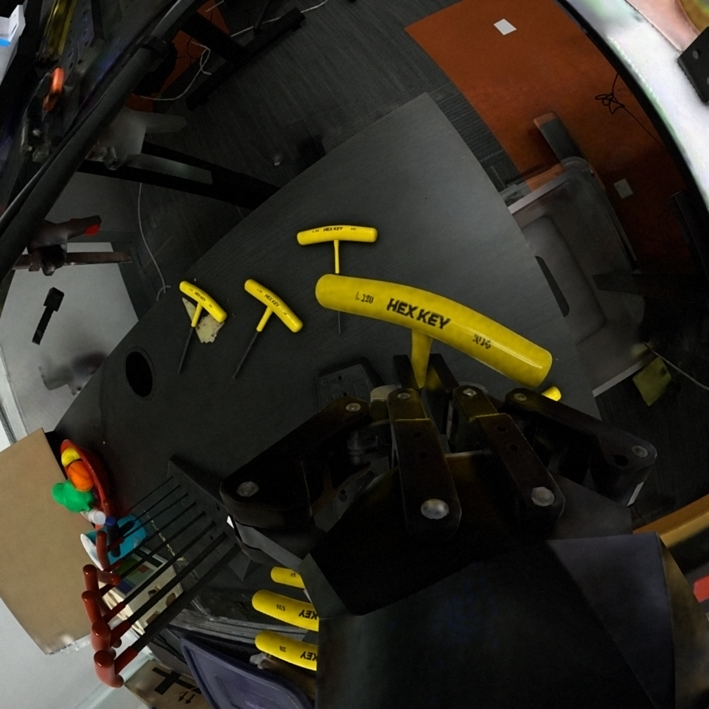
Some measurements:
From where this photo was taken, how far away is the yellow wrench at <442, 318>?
About 12.5cm.
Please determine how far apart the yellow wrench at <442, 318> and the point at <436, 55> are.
About 122.6cm.
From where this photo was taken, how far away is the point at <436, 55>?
About 84.6cm.
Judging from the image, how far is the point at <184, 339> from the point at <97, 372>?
About 26.8cm.
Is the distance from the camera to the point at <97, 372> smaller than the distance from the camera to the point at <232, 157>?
Yes.
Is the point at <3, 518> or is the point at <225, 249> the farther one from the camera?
The point at <3, 518>.
